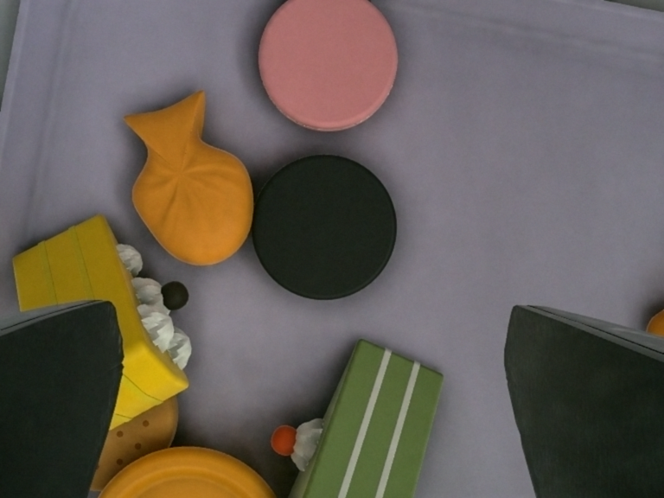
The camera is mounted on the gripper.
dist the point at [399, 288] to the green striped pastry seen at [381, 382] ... 32 mm
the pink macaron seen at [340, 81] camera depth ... 210 mm
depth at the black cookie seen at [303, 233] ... 210 mm
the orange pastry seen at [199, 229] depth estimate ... 203 mm
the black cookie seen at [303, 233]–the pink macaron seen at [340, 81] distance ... 50 mm
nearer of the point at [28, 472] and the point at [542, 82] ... The point at [28, 472]
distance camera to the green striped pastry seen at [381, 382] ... 214 mm
